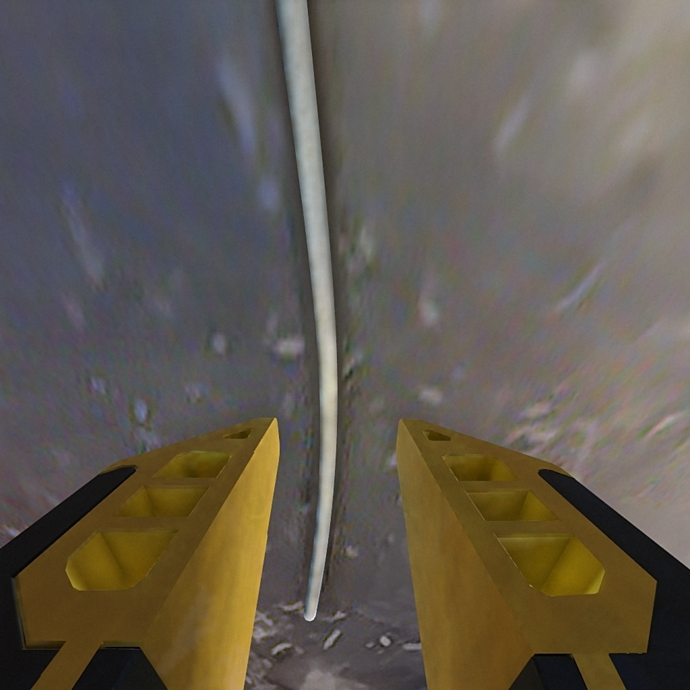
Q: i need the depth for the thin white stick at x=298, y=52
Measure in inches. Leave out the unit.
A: 2.7
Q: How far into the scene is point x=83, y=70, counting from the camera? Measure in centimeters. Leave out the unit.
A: 7.4
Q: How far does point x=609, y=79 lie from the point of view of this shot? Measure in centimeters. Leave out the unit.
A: 6.7
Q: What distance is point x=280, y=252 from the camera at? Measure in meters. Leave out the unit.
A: 0.094
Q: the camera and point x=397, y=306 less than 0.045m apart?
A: no
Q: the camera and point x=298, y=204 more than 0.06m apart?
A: yes
